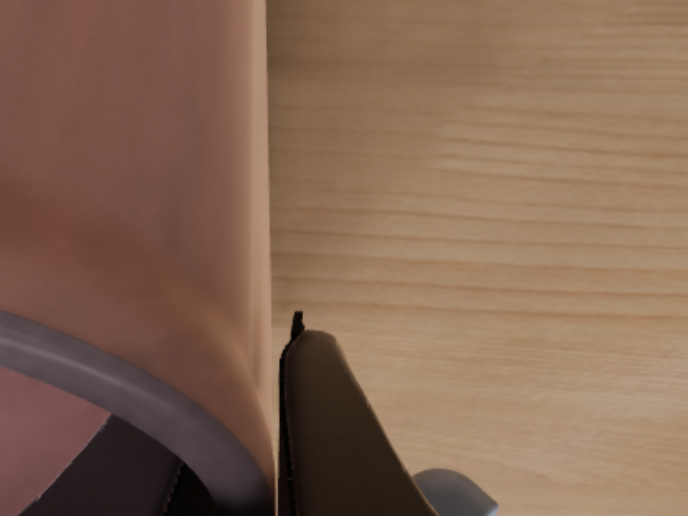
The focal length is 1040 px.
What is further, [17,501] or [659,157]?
[17,501]

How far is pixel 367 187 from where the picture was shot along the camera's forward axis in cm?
23.4

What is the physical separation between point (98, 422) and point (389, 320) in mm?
80

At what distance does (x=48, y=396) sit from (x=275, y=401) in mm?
71

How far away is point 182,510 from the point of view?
0.232ft

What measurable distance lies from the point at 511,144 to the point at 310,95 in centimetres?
4.5

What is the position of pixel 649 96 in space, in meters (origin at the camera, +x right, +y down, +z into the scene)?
(0.061, -0.033, 0.213)

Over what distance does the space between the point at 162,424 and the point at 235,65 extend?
0.033 m

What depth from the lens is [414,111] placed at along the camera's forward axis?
0.704 feet

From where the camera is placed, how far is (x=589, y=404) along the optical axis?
318 mm

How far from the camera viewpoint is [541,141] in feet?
0.731

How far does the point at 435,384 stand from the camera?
1.008ft

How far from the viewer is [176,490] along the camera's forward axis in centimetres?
6.9

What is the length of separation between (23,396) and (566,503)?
0.658 feet

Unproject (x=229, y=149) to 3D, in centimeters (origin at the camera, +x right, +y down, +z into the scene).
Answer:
(-0.8, -0.7, 7.0)

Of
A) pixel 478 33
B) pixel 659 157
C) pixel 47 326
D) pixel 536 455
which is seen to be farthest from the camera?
pixel 536 455

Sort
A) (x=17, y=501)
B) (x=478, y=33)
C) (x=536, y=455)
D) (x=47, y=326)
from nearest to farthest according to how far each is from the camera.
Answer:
(x=47, y=326), (x=478, y=33), (x=17, y=501), (x=536, y=455)

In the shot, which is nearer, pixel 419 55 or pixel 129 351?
pixel 129 351

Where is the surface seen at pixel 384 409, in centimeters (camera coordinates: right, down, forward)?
(1.2, 4.6, 31.9)

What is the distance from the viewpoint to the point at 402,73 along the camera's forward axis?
20.6 cm

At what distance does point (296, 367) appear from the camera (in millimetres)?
87

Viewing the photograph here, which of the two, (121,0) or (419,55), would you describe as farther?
(419,55)

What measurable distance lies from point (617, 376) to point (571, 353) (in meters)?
0.020
